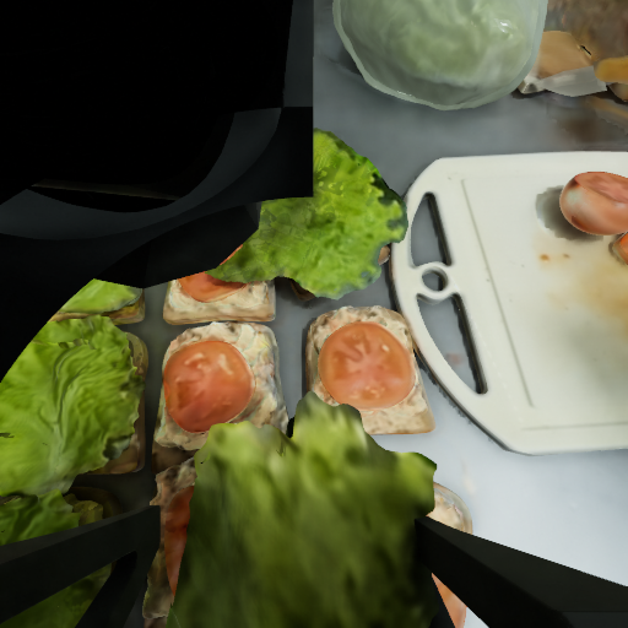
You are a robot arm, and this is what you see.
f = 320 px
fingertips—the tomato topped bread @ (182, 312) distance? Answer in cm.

19 centimeters.

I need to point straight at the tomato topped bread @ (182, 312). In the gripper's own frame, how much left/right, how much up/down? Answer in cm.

Left 9 centimeters, up 7 centimeters.

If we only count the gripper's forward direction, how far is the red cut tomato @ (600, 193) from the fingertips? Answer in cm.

14 centimeters.

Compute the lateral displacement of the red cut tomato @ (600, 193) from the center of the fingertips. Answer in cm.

Right 24 centimeters.

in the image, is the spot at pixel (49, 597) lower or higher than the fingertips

Lower.

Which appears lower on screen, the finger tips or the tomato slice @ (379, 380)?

The finger tips.

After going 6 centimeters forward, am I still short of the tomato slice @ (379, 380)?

Yes.

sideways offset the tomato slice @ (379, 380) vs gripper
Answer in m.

Right 0.06 meters.

